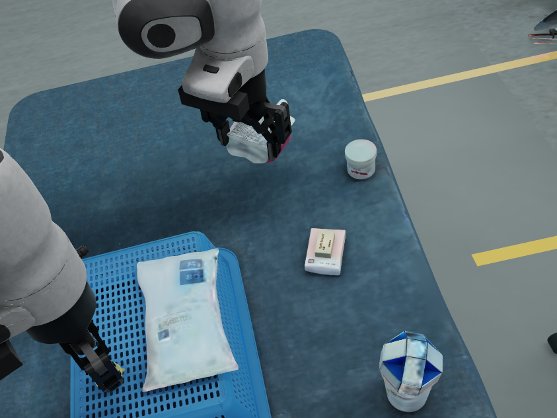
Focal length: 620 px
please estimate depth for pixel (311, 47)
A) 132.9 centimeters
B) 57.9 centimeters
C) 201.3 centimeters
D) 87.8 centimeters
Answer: A) 132.9 centimeters
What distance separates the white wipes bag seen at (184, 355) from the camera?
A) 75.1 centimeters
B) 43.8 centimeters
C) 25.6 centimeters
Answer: A) 75.1 centimeters
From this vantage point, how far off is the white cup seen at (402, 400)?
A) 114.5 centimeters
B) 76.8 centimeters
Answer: B) 76.8 centimeters
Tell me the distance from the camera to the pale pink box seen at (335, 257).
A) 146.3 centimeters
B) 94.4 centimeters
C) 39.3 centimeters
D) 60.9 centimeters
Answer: B) 94.4 centimeters
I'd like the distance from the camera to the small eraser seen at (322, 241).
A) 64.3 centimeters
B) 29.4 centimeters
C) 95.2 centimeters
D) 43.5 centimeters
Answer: C) 95.2 centimeters
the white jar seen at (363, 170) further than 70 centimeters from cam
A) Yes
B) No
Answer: A) Yes
